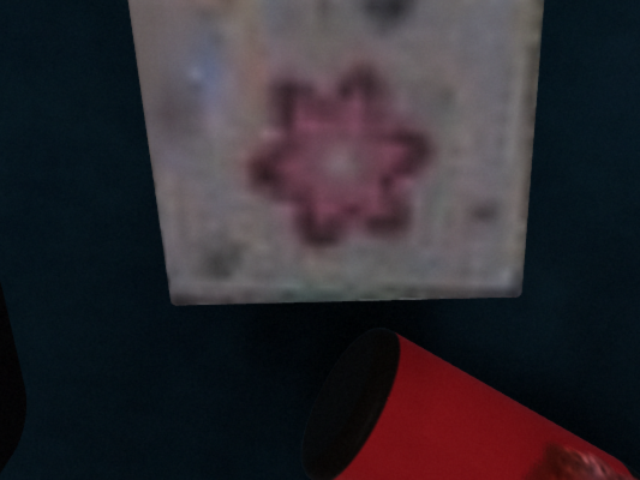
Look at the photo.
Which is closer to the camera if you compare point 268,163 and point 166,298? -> Point 268,163
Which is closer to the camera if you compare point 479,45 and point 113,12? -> Point 479,45
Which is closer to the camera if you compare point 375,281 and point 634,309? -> Point 375,281
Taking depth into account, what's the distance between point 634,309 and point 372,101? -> About 5.9 inches
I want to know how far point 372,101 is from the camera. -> About 3.9 inches
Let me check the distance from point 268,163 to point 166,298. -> About 4.9 inches
